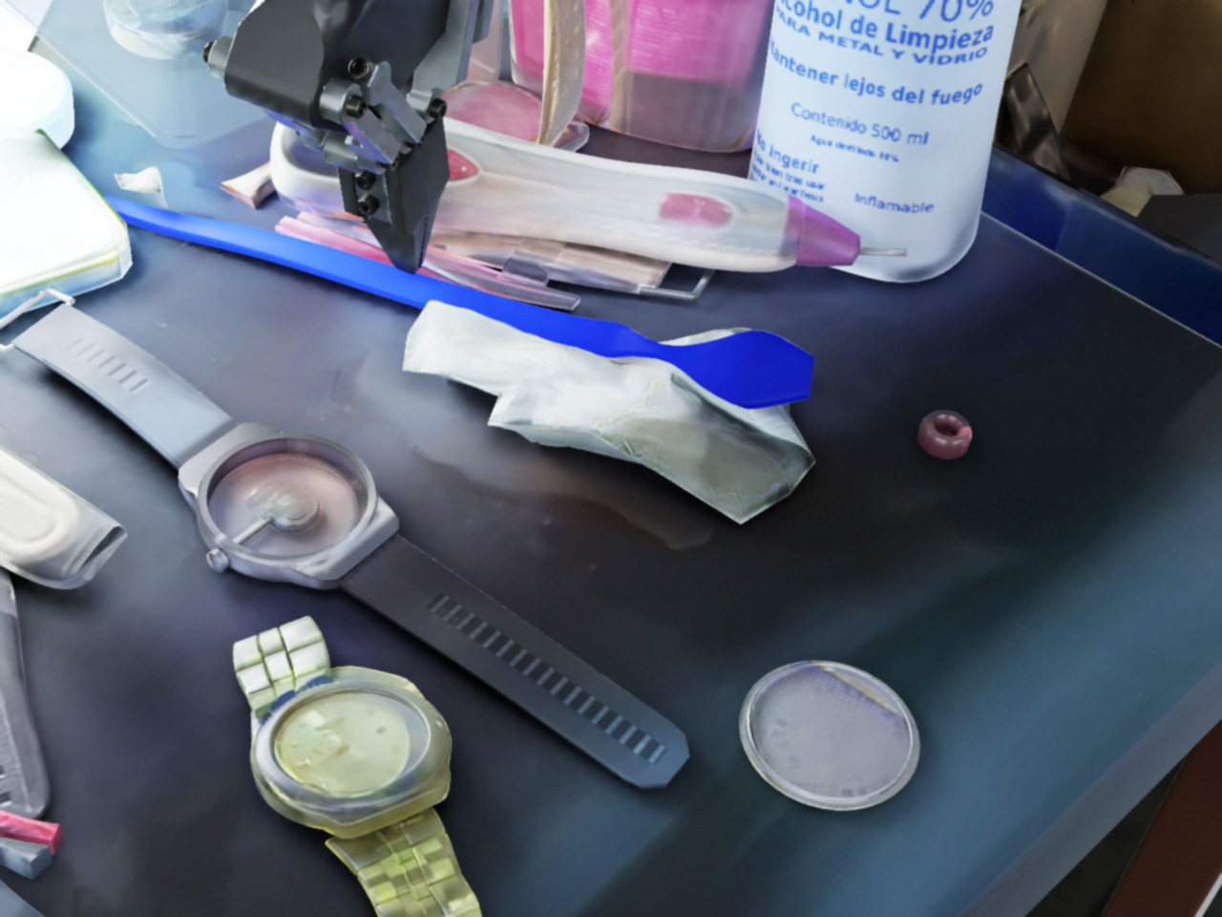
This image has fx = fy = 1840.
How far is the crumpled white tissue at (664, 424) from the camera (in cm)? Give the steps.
True size: about 11.8 cm
Endpoints: (412, 326), (801, 478)
Size in the image = sqrt((801 - 412)^2 + (478 - 326)^2) = 418 px
Distance from the camera = focal length * true size / size in the image = 1840 * 11.8 / 418 = 51.9 cm
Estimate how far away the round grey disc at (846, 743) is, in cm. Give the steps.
True size: about 4.5 cm
Endpoints: (747, 694), (911, 776)
Size in the image = sqrt((911 - 747)^2 + (776 - 694)^2) = 183 px
Distance from the camera = focal length * true size / size in the image = 1840 * 4.5 / 183 = 45.2 cm
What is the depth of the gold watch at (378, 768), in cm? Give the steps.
True size: about 4.3 cm
Endpoints: (258, 790), (450, 756)
Size in the image = sqrt((450 - 258)^2 + (790 - 756)^2) = 195 px
Distance from the camera = focal length * true size / size in the image = 1840 * 4.3 / 195 = 40.6 cm
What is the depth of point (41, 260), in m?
0.533
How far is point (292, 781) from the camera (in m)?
0.410
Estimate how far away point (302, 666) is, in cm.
44.5
